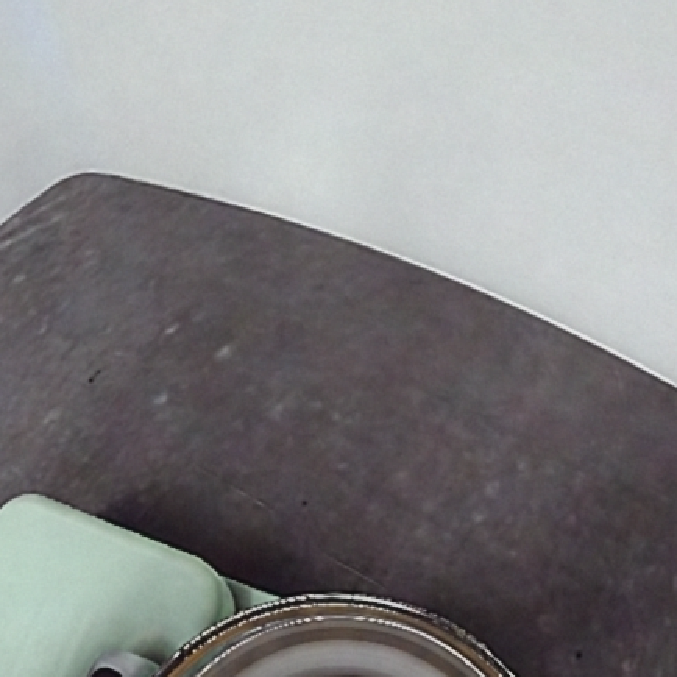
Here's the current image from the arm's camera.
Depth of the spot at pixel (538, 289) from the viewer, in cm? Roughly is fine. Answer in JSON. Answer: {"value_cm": 52}
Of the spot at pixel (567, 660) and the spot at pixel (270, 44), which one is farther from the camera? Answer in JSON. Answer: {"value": "spot at pixel (270, 44)"}
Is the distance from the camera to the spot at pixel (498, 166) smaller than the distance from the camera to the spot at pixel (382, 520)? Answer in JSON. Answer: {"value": false}
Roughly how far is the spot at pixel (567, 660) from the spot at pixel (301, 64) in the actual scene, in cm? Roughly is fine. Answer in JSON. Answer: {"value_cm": 53}
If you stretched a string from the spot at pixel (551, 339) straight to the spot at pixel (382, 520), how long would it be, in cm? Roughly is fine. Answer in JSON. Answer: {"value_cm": 25}
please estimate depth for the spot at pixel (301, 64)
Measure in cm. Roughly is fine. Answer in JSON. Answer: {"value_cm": 50}
